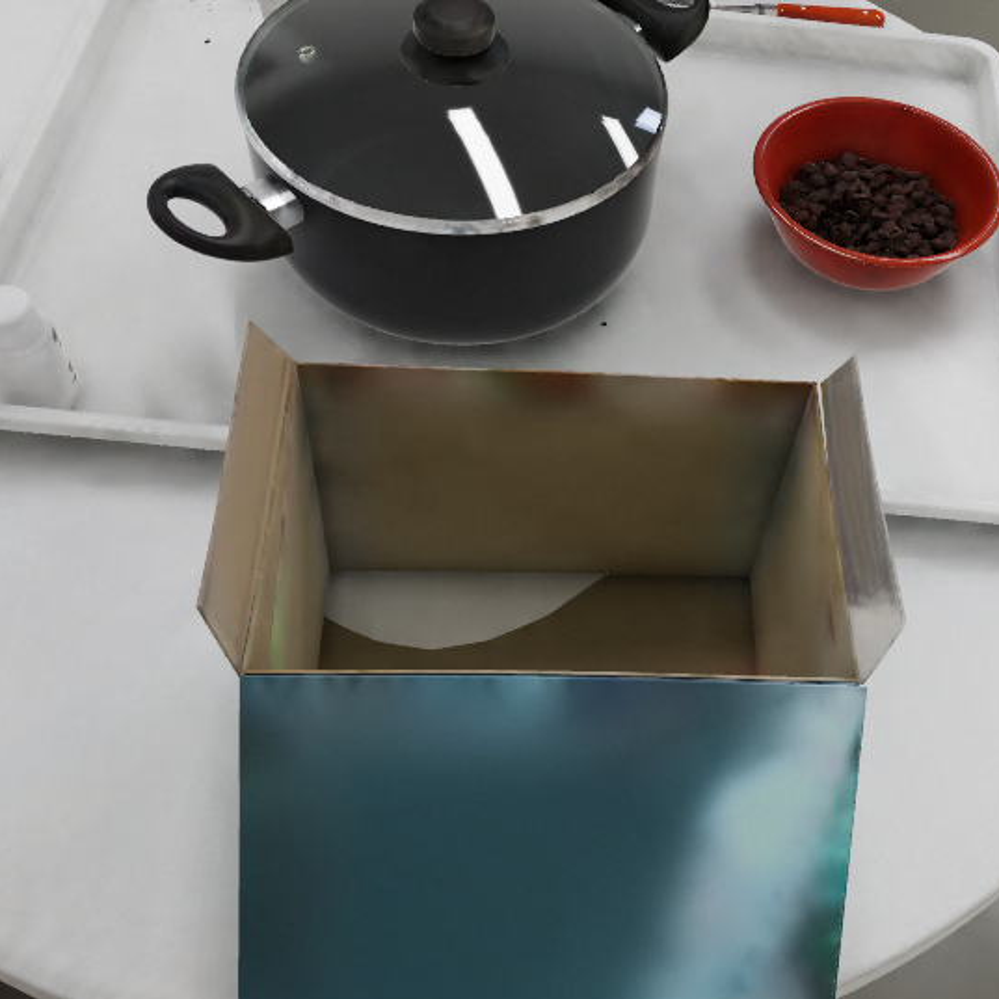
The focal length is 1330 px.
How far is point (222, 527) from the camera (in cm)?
49.0
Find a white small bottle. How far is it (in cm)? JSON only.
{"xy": [8, 352], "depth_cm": 69.3}
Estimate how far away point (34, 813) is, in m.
0.612
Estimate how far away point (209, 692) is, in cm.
65.6
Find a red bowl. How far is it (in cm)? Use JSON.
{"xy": [959, 166], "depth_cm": 88.7}
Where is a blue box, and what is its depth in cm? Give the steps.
Pixel: (650, 873)
Opposite edges: (240, 682), (864, 718)
Size in the image = √((864 - 240)² + (718 - 682)²) = 625 px
Actual size ≈ 23.3 cm
Depth = focal length · actual size / size in the image = 1330 · 23.3 / 625 = 49.6 cm
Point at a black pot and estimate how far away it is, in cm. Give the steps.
Pixel: (492, 294)
Opposite edges: (171, 238), (643, 242)
Size in the image = √((643 - 171)² + (242 - 238)²) = 472 px
Actual size ≈ 26.5 cm
Depth = focal length · actual size / size in the image = 1330 · 26.5 / 472 = 74.7 cm
